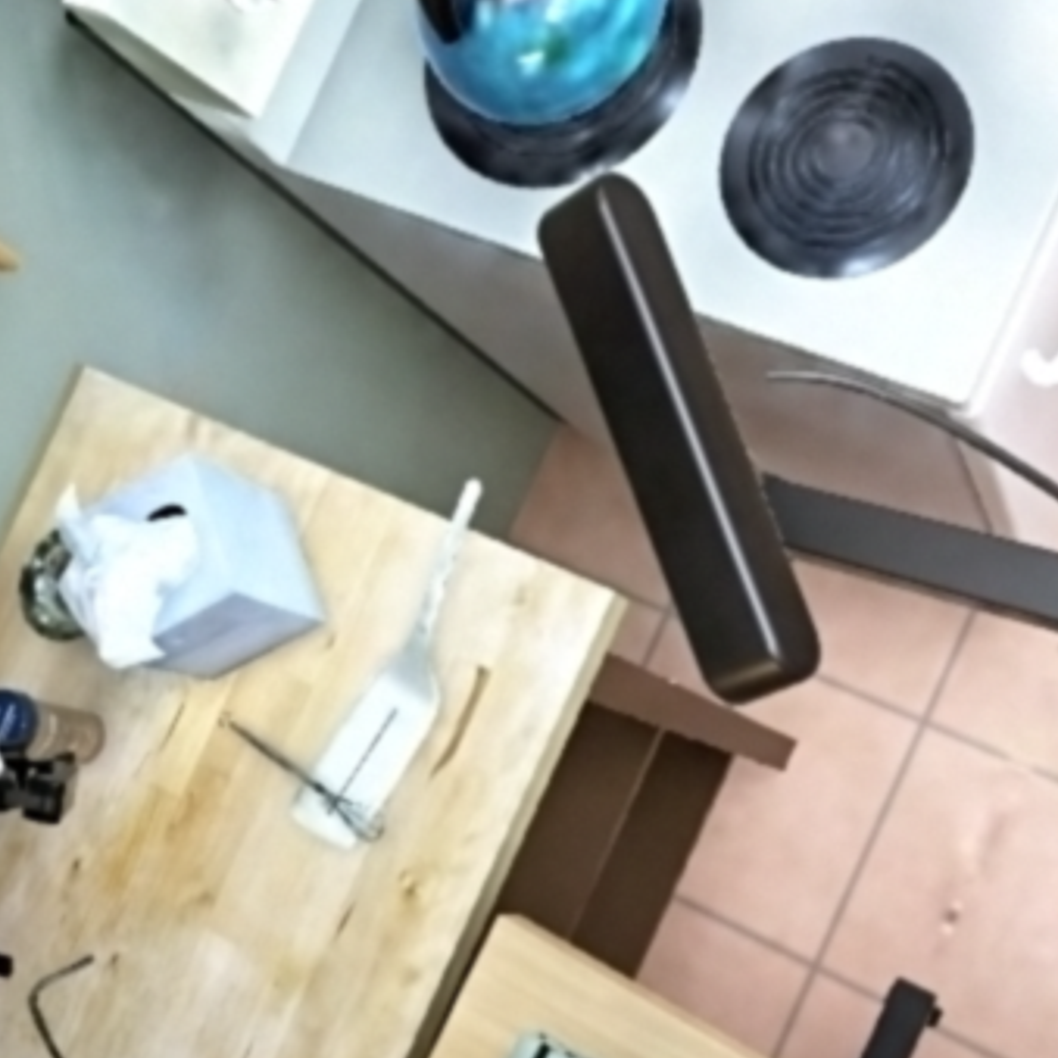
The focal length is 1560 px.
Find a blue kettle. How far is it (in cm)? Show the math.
Location: (500, 67)
Opposite edges: (412, 4), (663, 4)
Span in the image = 663 - 412 = 251 px
Physical span ≈ 18.6 cm
Depth = focal length × physical span / span in the image = 1560 × 18.6 / 251 = 115.6 cm
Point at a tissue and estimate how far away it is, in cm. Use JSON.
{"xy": [126, 557], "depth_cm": 109.4}
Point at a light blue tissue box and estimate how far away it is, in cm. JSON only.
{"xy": [235, 522], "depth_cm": 113.4}
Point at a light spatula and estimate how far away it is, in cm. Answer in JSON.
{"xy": [391, 700], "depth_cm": 117.1}
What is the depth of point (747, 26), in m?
1.168
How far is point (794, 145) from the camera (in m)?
1.139
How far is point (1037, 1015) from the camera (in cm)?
184.4
